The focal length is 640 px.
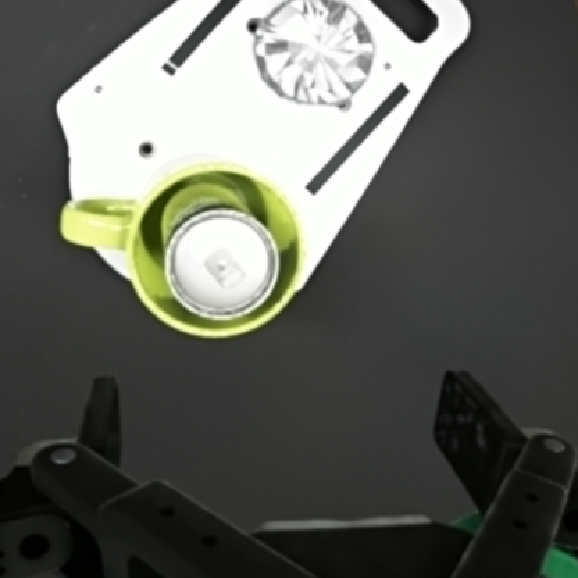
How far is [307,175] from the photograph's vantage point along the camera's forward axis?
0.398m

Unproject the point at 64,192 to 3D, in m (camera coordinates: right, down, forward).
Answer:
(-0.139, -0.065, 0.388)

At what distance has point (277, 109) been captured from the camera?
0.383 metres

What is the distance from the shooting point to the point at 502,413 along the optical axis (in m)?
0.142

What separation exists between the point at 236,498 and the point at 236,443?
0.161 ft

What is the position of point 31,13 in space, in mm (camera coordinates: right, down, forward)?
(-148, -179, 352)

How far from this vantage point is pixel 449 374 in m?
0.164

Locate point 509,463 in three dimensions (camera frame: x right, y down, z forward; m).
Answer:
(0.050, 0.036, 0.132)

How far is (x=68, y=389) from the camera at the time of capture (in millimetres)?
426

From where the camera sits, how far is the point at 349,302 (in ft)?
1.474

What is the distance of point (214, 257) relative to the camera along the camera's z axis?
285 millimetres

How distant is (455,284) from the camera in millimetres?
461

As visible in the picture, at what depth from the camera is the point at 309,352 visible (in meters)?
0.454
